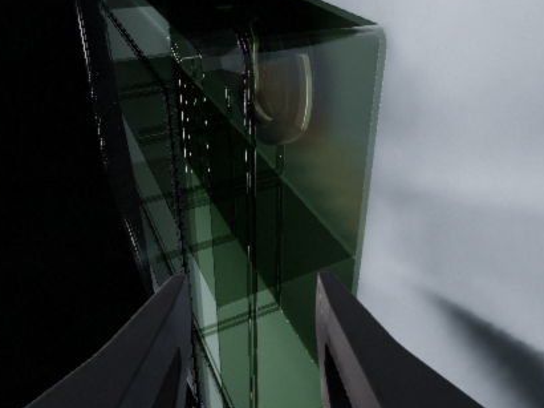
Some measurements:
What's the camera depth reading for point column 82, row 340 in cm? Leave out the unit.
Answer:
139.1
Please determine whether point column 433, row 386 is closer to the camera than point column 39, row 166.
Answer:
yep
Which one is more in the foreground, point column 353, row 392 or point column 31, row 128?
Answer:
point column 353, row 392
